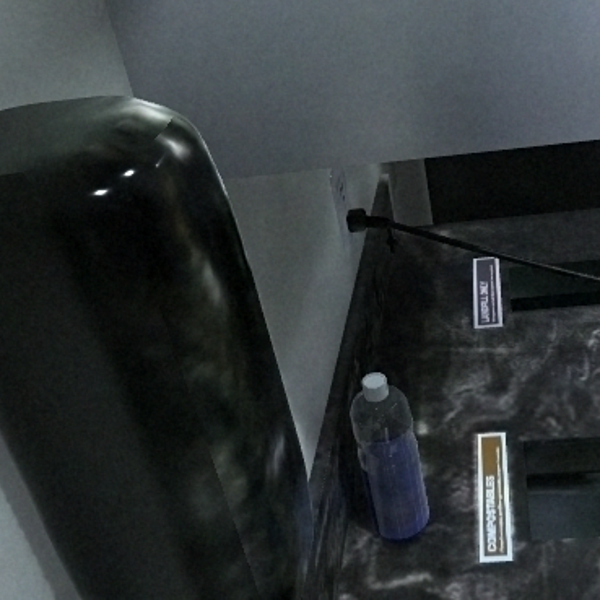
In reality, the plastic bottle is 5.7 cm wide.
The camera is separated from the plastic bottle by 76.8 cm.
